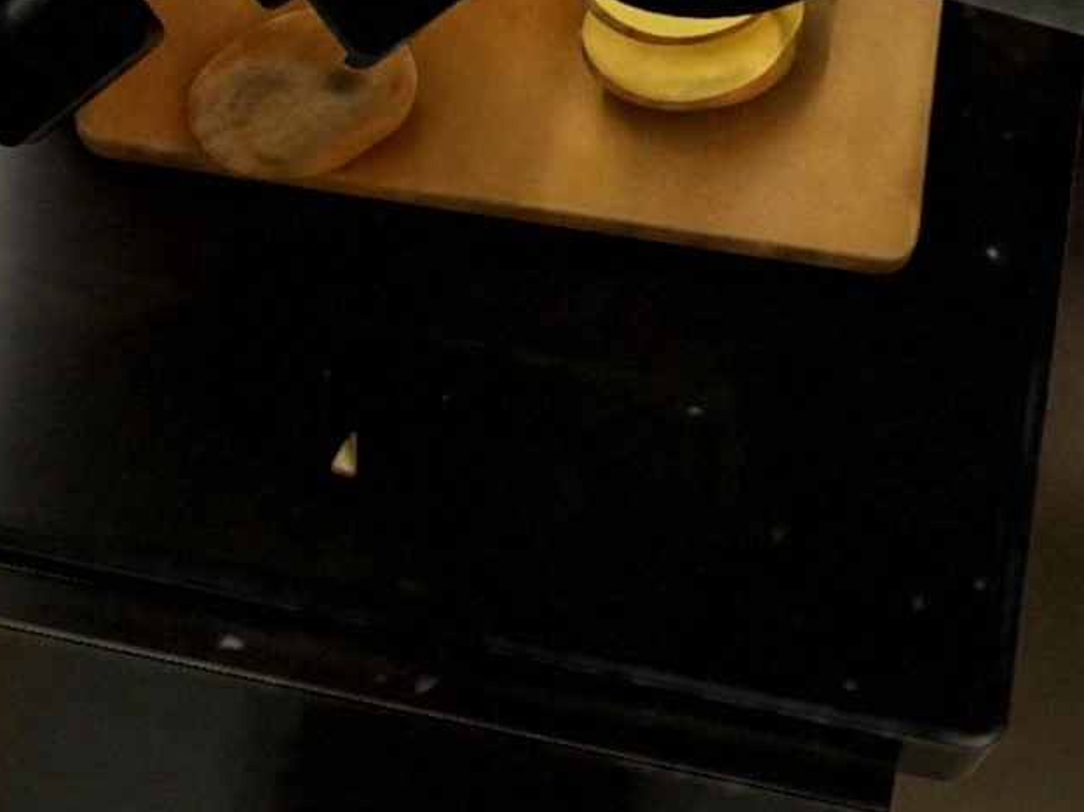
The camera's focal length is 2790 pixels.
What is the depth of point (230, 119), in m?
0.78
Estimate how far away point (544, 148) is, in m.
0.79
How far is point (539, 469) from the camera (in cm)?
75.9
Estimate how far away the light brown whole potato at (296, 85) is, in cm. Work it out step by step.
True size ≈ 4.7 cm
Opposite edges: (258, 26), (346, 162)
Apparent size = √((346 - 258)² + (162 - 26)²) = 162 px
Distance = focal length · true size / apparent size = 2790 · 4.7 / 162 = 80.9 cm
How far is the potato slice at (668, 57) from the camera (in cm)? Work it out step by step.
True size ≈ 5.7 cm
Opposite edges: (583, 62), (787, 52)
Apparent size = √((787 - 583)² + (62 - 52)²) = 204 px
Distance = focal length · true size / apparent size = 2790 · 5.7 / 204 = 78.0 cm
